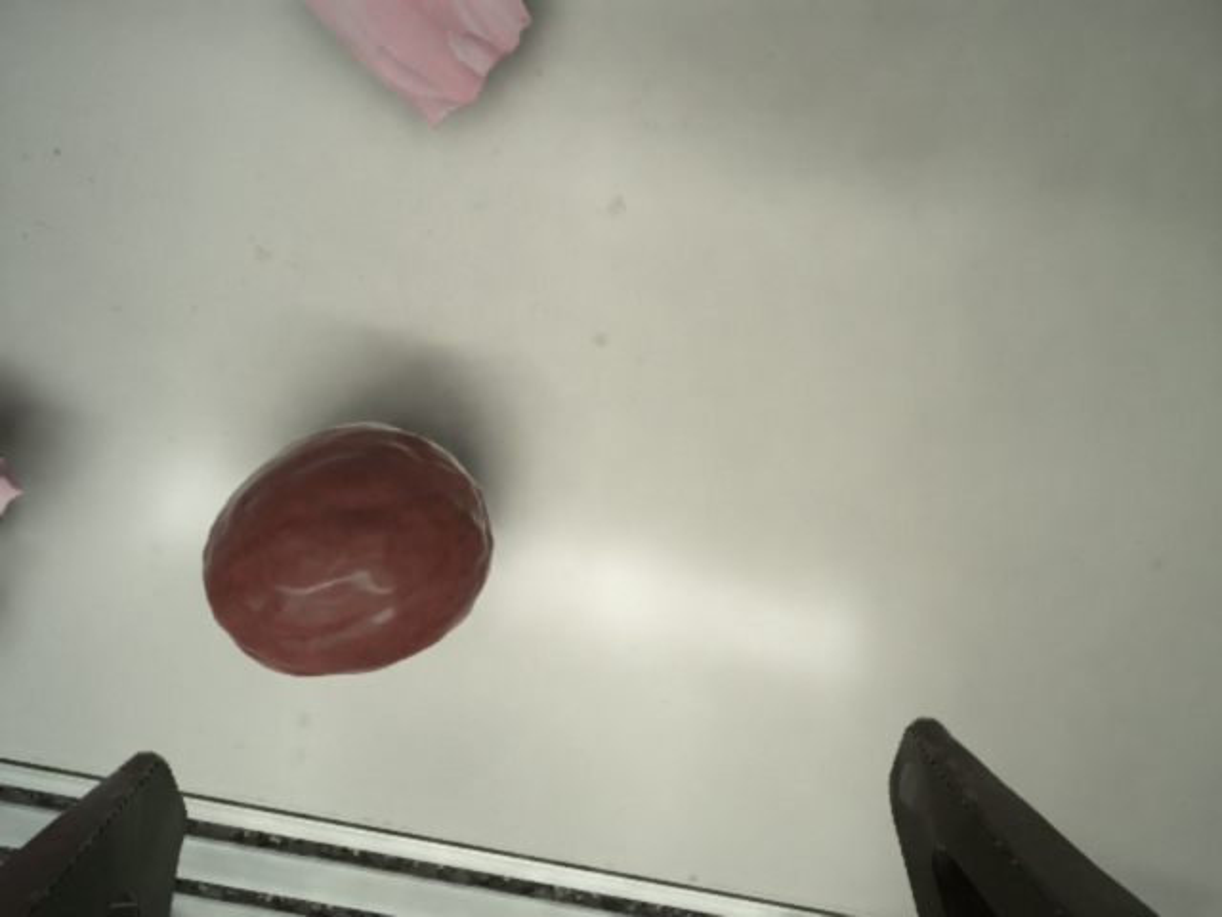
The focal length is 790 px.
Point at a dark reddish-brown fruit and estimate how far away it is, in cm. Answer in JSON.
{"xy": [312, 530], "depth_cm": 20.6}
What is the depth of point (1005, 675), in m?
0.294
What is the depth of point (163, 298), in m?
0.258
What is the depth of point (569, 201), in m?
0.249
